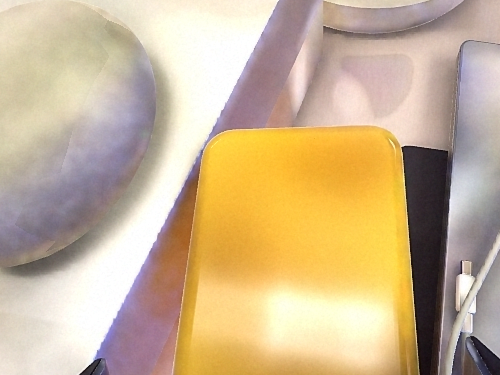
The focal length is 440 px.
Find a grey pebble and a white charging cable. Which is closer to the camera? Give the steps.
Grey pebble: at (49, 84), depth ≈ 11.8 cm
White charging cable: at (468, 287), depth ≈ 21.1 cm
Compare the depths: 11.8 < 21.1
Closer: grey pebble
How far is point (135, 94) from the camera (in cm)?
13.4
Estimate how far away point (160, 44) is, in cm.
16.9
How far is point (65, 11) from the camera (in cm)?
13.4
